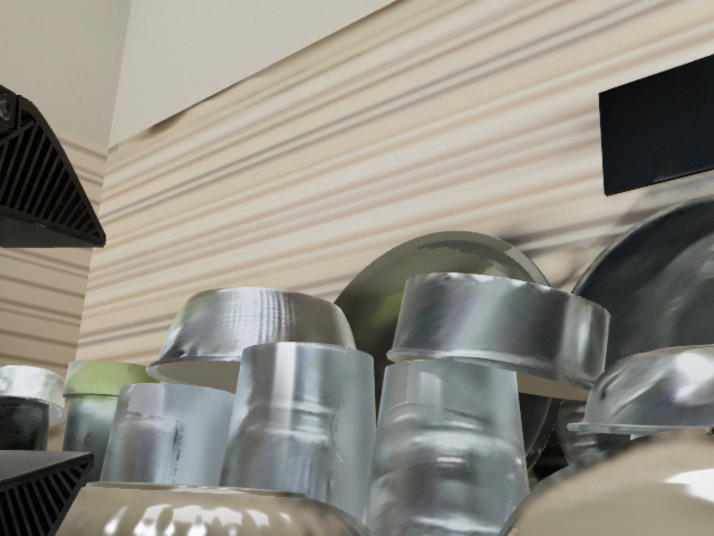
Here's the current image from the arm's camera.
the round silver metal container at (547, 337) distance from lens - 456 millimetres
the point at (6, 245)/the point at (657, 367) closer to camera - the point at (6, 245)
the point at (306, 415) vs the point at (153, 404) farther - the point at (153, 404)
